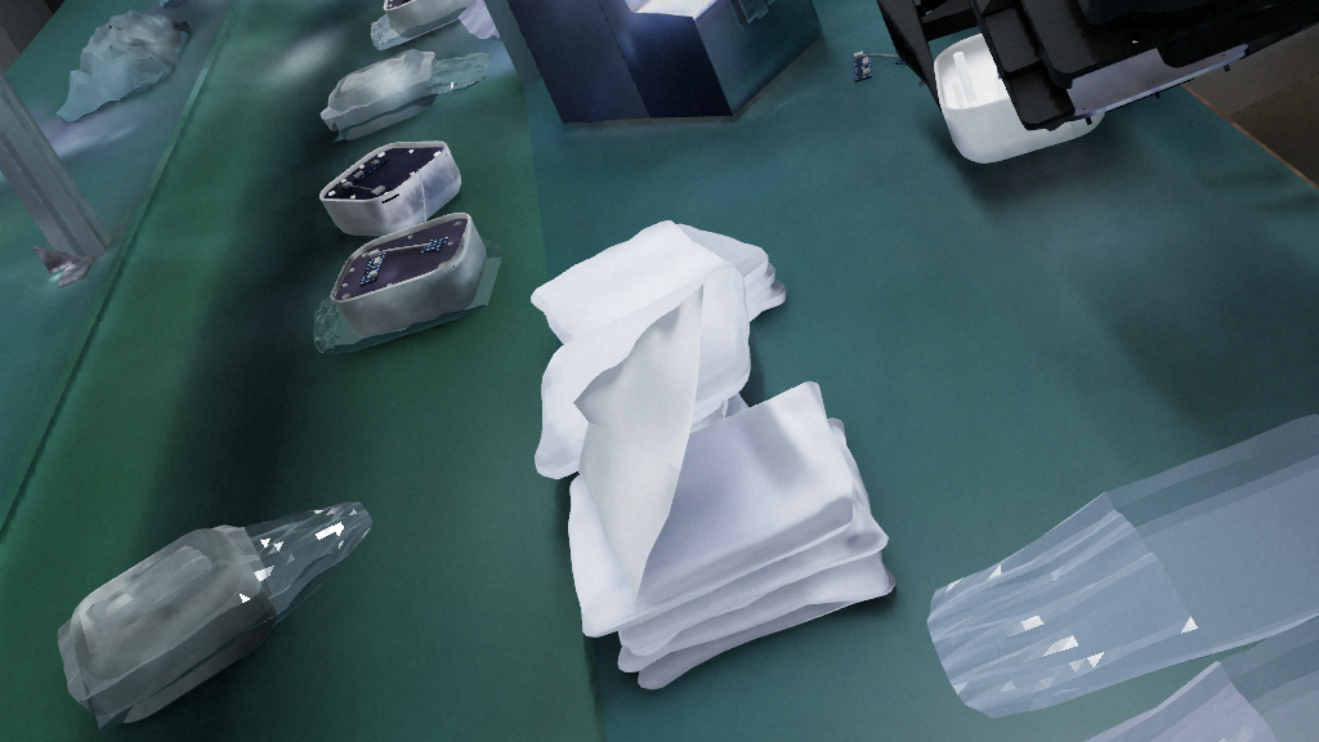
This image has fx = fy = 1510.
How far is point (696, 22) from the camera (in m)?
1.097
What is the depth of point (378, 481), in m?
0.905
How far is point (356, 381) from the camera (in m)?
1.027
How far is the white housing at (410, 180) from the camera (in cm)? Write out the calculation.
Real size ~ 11.3 cm
Opposite edges: (332, 219), (453, 159)
Size in pixels = sqrt((453 - 332)**2 + (219 - 159)**2) = 135 px
Depth = focal length * real size / size in pixels = 1510 * 11.3 / 135 = 126.4 cm
